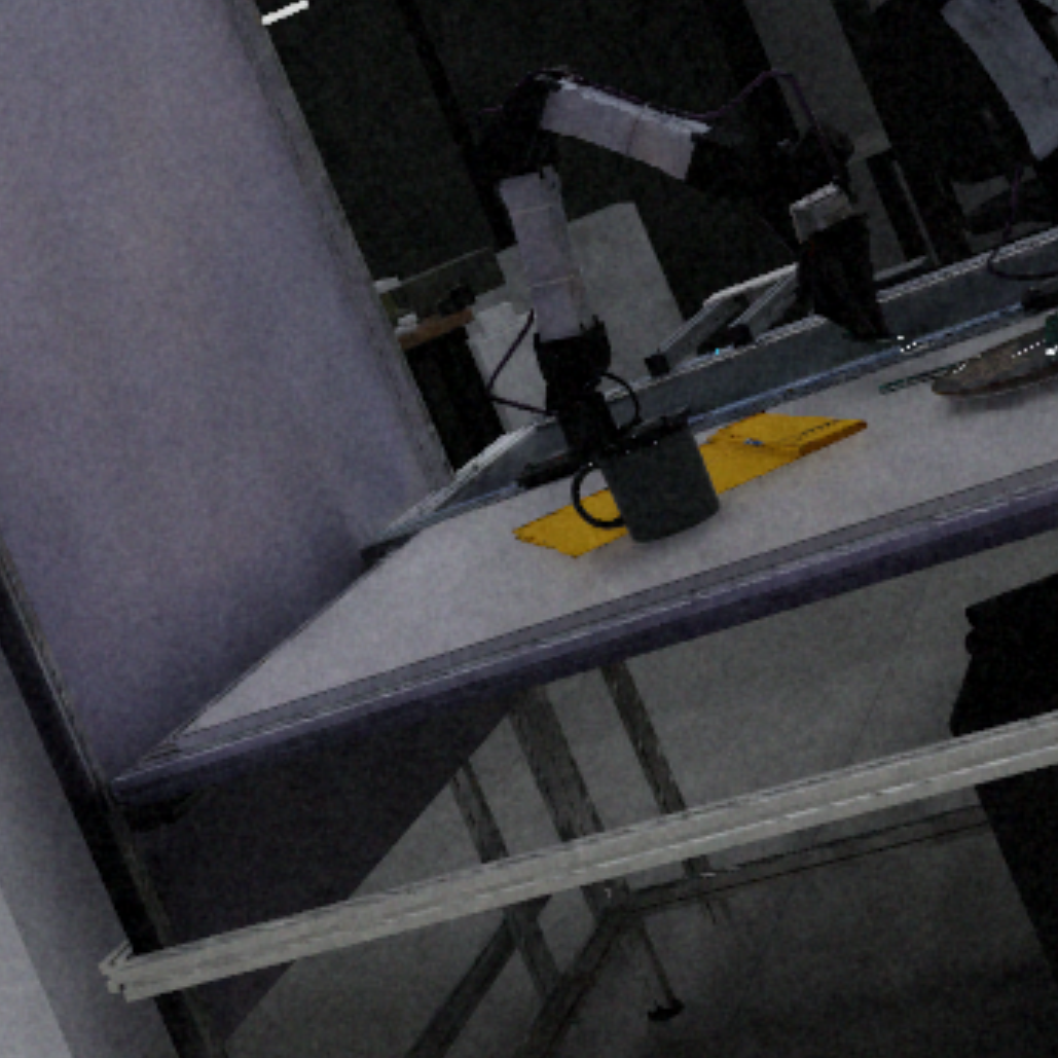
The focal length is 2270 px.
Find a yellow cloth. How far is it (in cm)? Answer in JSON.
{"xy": [772, 433], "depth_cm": 227.7}
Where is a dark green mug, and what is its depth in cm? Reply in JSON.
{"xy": [655, 476], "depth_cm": 203.2}
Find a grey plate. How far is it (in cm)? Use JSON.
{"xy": [1000, 368], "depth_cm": 213.7}
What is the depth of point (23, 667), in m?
2.082
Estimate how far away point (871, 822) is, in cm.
339.3
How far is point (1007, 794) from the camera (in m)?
2.321
